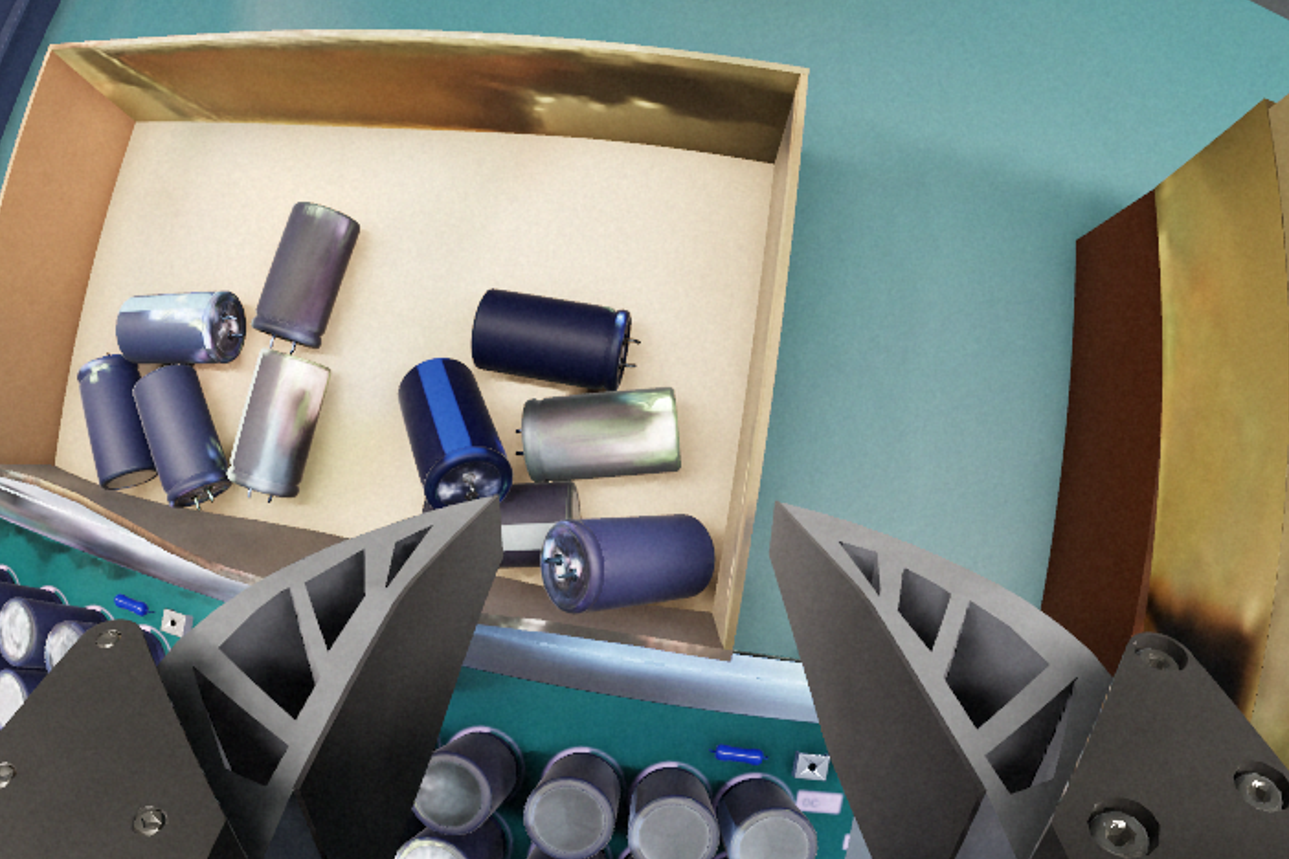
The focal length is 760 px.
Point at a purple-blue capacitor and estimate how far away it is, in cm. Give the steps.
Location: (641, 562)
Edge pixels: (540, 569), (714, 556)
Apparent size = sqrt((714 - 540)**2 + (569 - 556)**2) = 174 px
Physical size ~ 6.9 cm
Depth = focal length * physical size / apparent size = 760 * 6.9 / 174 = 30.1 cm
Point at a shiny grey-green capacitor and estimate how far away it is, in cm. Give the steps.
Location: (621, 448)
Edge pixels: (521, 442), (679, 428)
Apparent size = sqrt((679 - 521)**2 + (442 - 428)**2) = 159 px
Physical size ~ 6.2 cm
Depth = focal length * physical size / apparent size = 760 * 6.2 / 159 = 29.6 cm
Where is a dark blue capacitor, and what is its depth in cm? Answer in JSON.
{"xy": [443, 456], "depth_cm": 27.4}
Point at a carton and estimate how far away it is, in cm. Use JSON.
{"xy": [1220, 546], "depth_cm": 20.0}
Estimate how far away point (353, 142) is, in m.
0.354
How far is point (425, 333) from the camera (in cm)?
34.1
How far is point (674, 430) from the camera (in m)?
0.297
